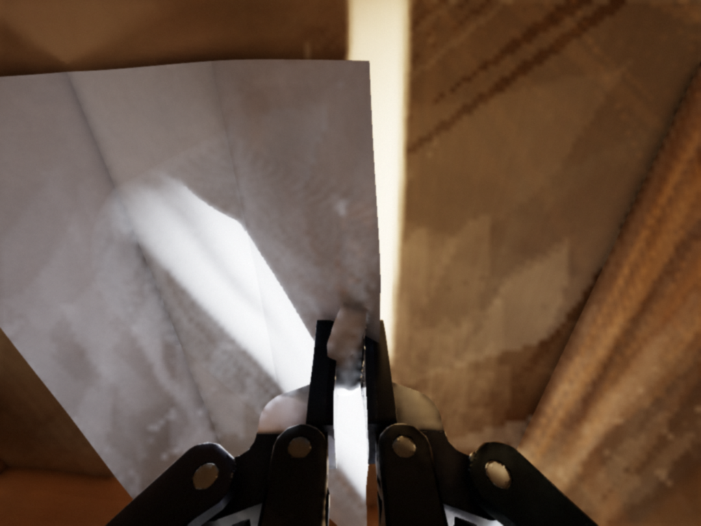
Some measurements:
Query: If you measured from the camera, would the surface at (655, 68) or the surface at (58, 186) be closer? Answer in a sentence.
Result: Between the surface at (655, 68) and the surface at (58, 186), the one more in the foreground is the surface at (655, 68).
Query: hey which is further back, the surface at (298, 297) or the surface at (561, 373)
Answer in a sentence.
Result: Depth comparison of the surface at (298, 297) and the surface at (561, 373): the farther is the surface at (561, 373).
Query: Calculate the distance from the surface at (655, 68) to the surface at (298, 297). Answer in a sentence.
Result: The estimated distance from the surface at (298, 297) to the surface at (655, 68) is 12.5 cm.
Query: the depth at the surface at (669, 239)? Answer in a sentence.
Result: The surface at (669, 239) sits 10.2 cm from the camera.
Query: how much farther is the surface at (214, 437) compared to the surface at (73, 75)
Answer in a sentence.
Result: The distance from the camera to the surface at (214, 437) exceeds that to the surface at (73, 75) by 11.4 cm.
